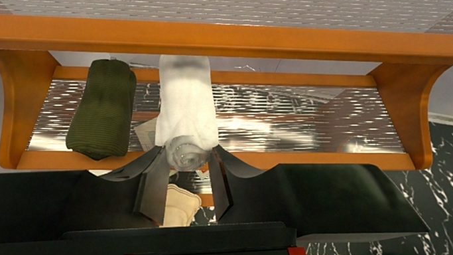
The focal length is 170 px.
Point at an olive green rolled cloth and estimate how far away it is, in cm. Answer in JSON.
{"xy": [95, 131], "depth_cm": 15.2}
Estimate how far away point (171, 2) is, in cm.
12.2
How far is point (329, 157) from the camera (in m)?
0.212
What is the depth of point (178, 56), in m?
0.141
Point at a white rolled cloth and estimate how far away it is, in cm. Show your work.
Position in the image: (189, 100)
Edge pixels: (160, 112), (215, 114)
Size in the image = √((215 − 160)² + (114 − 112)²) = 55 px
Real size ≈ 4.1 cm
Distance from the camera = focal length × real size ÷ size in the image = 170 × 4.1 ÷ 55 = 12.7 cm
